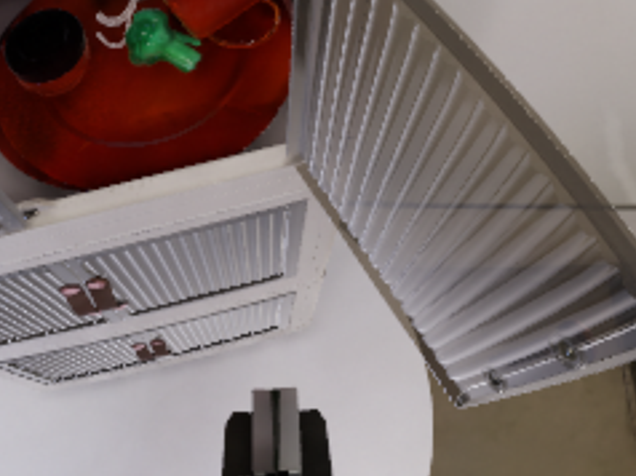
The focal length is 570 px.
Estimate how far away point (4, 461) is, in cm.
76.9
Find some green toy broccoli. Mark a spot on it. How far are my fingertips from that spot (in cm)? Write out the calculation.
Where the fingertips would meet: at (277, 410), depth ≈ 14.4 cm
Green toy broccoli: at (150, 49), depth ≈ 41.3 cm
Forward = object depth − fingertip depth = 41.3 − 14.4 = 26.9 cm
Right of the fingertips ≈ -9.6 cm
Down from the fingertips ≈ -15.5 cm
Total distance = √(forward² + right² + down²) = √(26.9² + (-9.6)² + (-15.5)²) = 32.5 cm
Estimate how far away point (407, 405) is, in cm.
83.4
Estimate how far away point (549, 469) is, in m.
1.39
